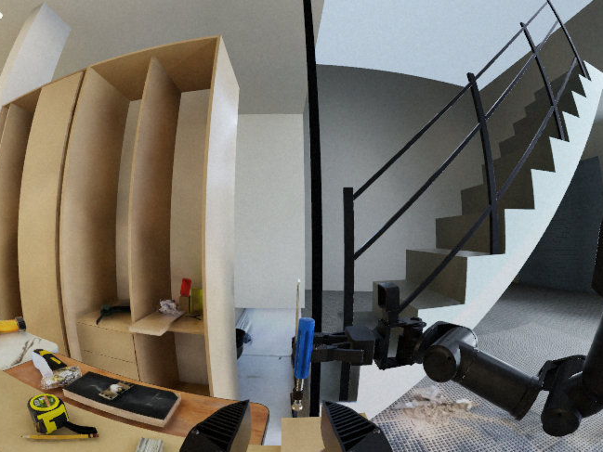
[request] Does aligning the hand with the black board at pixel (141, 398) involve moving right? (Y/N)
[reply] N
[request] If I'm the end effector, what's the offset to the yellow tape measure from my fingertips?
[reply] 35cm to the left / 16cm down / 12cm forward
[request] Left of the end effector or right of it, where's the clamp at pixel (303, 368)?
[reply] right
[request] need to line the fingers up with the spot at pixel (39, 400), which way, left or right?
[reply] left
[request] Along the line the hand is pointing, how far ahead of the fingertips does the black board lie?
[reply] ~29cm
[request] Compute the depth of the clamp in camera coordinates.
[reply] ~38cm
[request] Is it an upward or downward move in the gripper's image to point at the spot at pixel (39, 400)?
[reply] down
[request] Camera-to-spot at pixel (39, 400) range?
[reply] ~25cm
